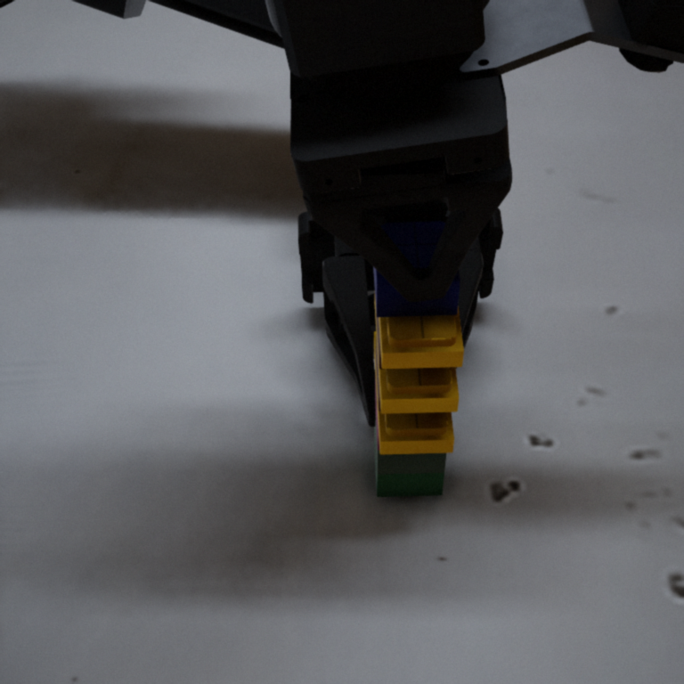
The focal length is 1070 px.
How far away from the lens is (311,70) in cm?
30.9

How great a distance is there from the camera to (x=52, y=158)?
0.696 m

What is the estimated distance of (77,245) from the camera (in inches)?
25.23

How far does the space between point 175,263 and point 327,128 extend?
0.318 metres

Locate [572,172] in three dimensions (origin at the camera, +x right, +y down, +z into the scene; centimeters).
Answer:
(14.5, -10.7, 67.6)

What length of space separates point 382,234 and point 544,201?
0.302m

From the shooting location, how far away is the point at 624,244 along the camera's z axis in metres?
0.632

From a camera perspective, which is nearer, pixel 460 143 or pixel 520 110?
pixel 460 143

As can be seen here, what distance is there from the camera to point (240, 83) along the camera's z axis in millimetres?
747

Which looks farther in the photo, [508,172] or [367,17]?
[508,172]

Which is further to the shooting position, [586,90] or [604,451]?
[586,90]

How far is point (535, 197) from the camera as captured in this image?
66.1cm

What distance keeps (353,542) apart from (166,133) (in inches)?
13.20

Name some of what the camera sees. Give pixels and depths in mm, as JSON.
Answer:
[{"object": "yellow flat brick", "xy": [435, 336], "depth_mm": 414}]

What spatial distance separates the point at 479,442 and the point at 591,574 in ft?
0.287

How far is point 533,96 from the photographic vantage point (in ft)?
2.393

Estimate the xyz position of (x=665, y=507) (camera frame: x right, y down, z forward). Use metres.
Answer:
(0.155, 0.079, 0.512)

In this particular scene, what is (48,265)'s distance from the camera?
24.80 inches
